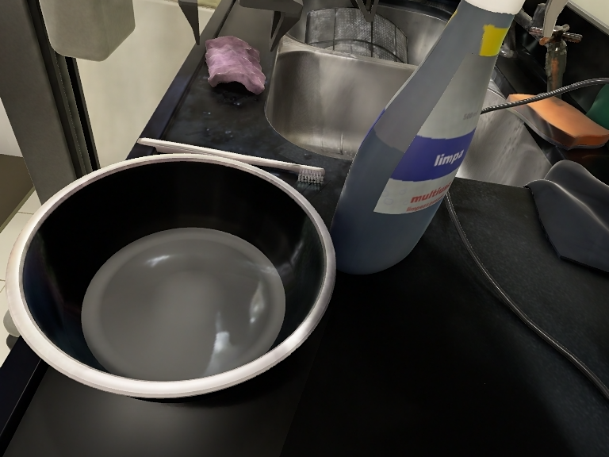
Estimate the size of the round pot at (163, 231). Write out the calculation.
Physical size ≈ 17.0 cm
Edges: (5, 278), (335, 278)
Size in the image = 335 − 5 = 330 px
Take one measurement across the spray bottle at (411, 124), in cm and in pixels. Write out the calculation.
Physical size ≈ 6.3 cm
Edges: (382, 110), (466, 152)
Size in the image = √((466 − 382)² + (152 − 110)²) = 94 px
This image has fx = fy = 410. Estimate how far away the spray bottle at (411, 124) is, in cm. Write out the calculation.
Depth = focal length × physical size ÷ size in the image = 410 × 6.3 ÷ 94 = 27.5 cm
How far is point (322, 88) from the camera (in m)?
0.744
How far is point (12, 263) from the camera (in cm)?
20.7
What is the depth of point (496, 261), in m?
0.368
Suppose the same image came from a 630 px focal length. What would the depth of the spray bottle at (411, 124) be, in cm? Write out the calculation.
Depth = focal length × physical size ÷ size in the image = 630 × 6.3 ÷ 94 = 42.2 cm
